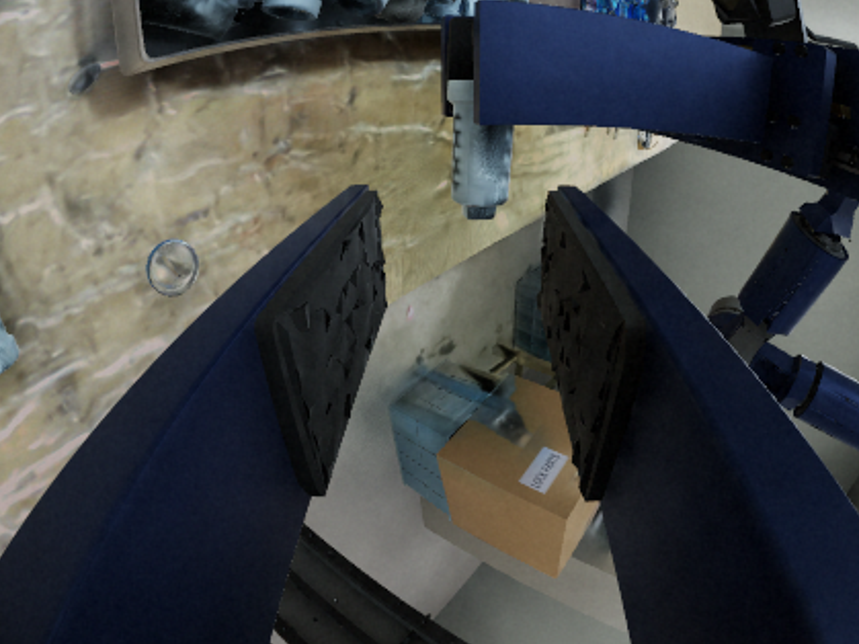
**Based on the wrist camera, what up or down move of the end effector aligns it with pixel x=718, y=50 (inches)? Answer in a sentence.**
According to the wrist camera, pixel x=718, y=50 sits relative to the claw's center line at 1.8 inches up.

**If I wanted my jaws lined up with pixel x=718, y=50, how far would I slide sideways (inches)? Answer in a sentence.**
The left/right displacement of pixel x=718, y=50 relative to the tool tip is 2.6 inches to the right.

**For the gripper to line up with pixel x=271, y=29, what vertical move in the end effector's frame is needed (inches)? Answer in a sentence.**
The up/down offset of pixel x=271, y=29 from the tool axis, in the gripper's own frame, is 2.2 inches up.

